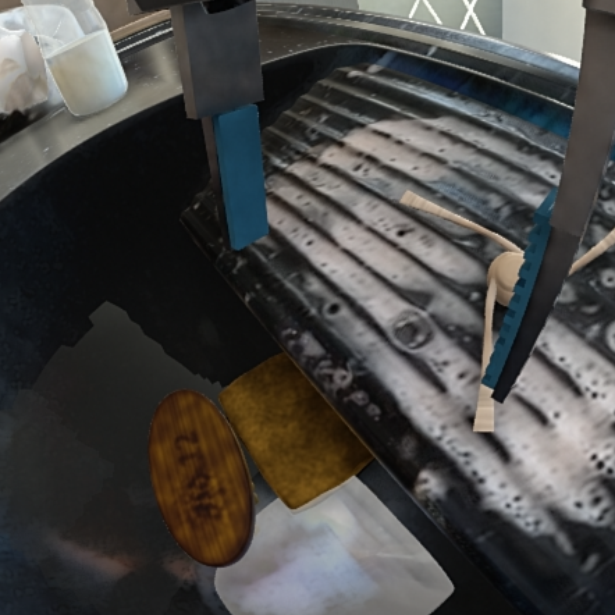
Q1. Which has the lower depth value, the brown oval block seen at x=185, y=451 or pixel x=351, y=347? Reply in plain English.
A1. Pixel x=351, y=347 sits closer.

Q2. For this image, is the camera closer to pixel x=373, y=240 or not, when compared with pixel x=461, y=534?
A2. no

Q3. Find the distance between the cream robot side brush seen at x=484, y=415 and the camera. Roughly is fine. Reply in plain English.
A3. Looks like 17 centimeters.

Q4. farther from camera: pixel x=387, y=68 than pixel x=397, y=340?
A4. yes

